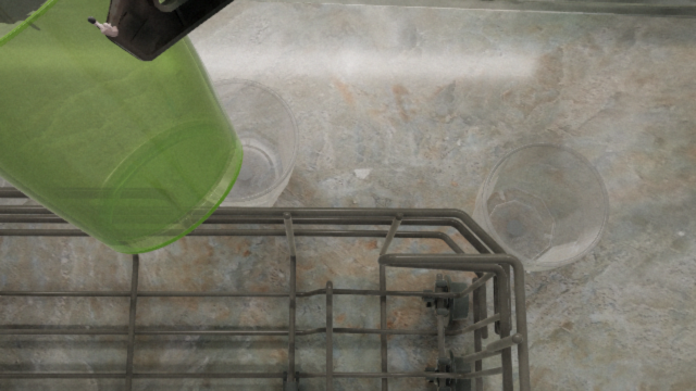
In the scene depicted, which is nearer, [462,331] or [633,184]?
[462,331]

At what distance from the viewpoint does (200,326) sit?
23.72 inches

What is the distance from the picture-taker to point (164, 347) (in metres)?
0.60

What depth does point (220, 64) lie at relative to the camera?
0.65 m

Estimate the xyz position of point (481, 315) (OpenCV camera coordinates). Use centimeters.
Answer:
(8.2, 7.4, 51.3)

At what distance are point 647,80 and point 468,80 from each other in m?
0.14

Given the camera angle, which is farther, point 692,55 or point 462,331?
point 692,55

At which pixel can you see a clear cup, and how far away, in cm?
[551, 205], 61.8 cm

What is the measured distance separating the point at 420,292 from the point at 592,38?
26.0 centimetres

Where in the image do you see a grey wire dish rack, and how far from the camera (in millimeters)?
[448,304], 591 millimeters

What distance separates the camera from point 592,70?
662 mm

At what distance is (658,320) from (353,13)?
330 mm

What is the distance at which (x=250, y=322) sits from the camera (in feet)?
1.99

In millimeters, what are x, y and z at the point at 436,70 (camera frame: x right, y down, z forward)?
(69, -98, 656)

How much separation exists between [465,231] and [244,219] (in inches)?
5.04

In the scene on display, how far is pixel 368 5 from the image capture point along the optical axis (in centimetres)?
66.5

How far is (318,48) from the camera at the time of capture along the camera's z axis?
65.5 centimetres

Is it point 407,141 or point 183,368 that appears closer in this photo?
point 183,368

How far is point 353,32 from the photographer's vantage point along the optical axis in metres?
0.66
